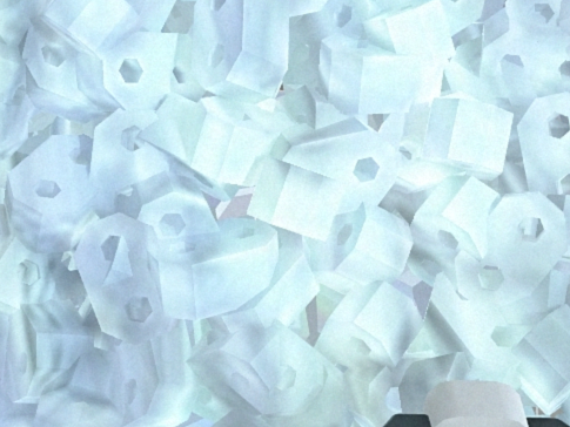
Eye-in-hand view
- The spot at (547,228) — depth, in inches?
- 5 inches
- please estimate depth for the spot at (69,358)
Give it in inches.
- 5 inches
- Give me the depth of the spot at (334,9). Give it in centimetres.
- 15 centimetres
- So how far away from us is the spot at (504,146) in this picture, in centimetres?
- 13 centimetres
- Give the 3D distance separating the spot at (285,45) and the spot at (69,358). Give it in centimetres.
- 5 centimetres
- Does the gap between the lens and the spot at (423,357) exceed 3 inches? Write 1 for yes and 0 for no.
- 1
